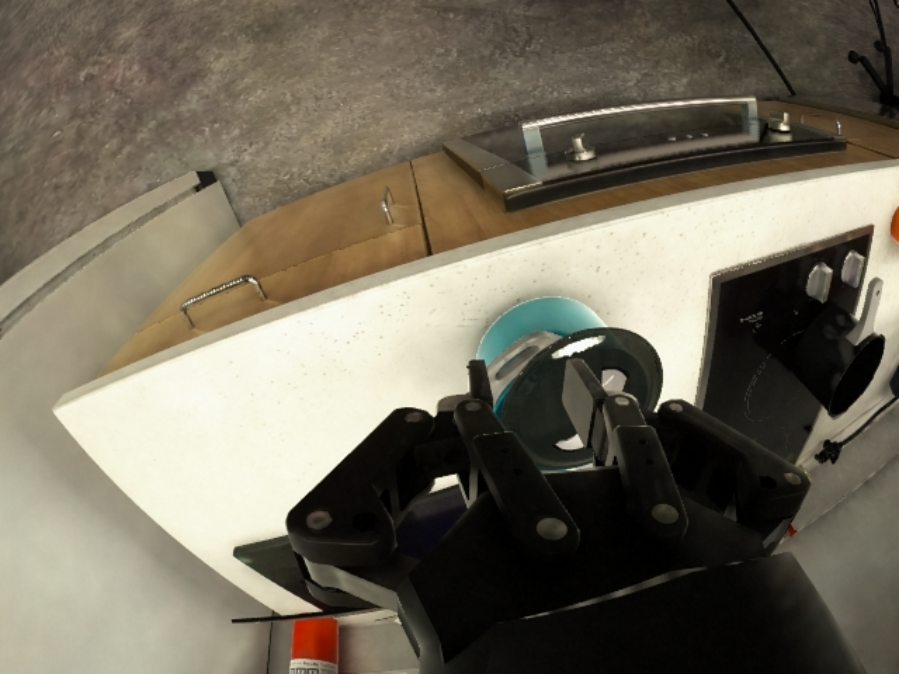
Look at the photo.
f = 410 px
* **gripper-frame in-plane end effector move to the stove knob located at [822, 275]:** 36.3cm right, 3.4cm up
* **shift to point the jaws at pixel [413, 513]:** 6.9cm left, 23.7cm down
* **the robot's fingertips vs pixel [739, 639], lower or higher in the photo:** higher
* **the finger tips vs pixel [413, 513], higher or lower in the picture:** higher
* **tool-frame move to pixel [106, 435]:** 40.7cm left, 13.7cm down, 11.6cm forward
